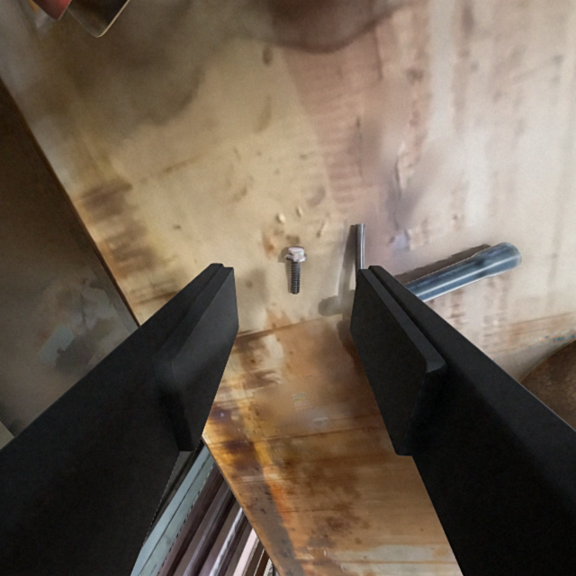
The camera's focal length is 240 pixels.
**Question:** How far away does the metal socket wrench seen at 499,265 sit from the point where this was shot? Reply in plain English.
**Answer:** The depth of the metal socket wrench seen at 499,265 is 4.4 inches.

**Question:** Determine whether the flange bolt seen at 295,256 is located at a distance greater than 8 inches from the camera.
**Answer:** No

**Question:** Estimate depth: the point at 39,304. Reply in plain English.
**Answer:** Measured from the camera, the point at 39,304 is 55.5 inches away.

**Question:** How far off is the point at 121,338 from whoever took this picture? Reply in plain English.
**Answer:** From where the picture was taken, the point at 121,338 is about 55.9 inches away.

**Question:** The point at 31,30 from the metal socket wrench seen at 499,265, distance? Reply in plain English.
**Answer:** The distance separating the point at 31,30 and the metal socket wrench seen at 499,265 is roughly 9.9 inches.

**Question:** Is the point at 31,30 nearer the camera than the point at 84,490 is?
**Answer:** No

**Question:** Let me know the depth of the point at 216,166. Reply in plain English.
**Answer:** Looking through the camera, the point at 216,166 is about 5.0 inches away.

